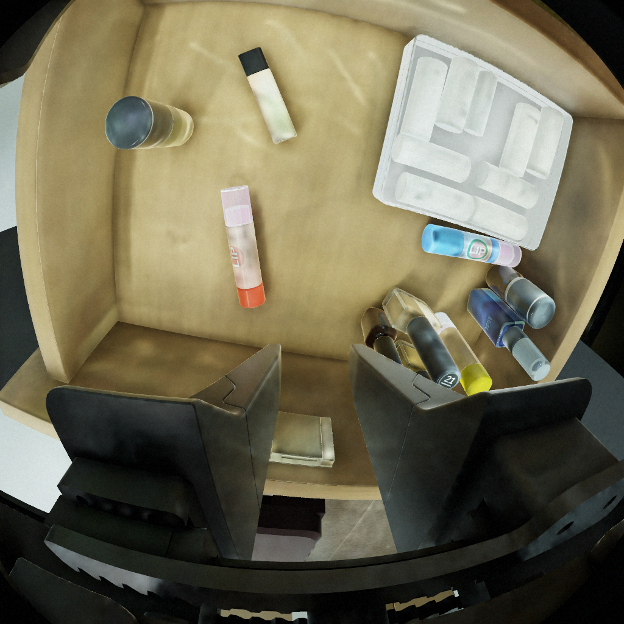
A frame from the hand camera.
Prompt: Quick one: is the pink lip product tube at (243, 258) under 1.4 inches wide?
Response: yes

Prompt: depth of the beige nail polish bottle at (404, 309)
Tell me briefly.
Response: 7.0 inches, roughly.

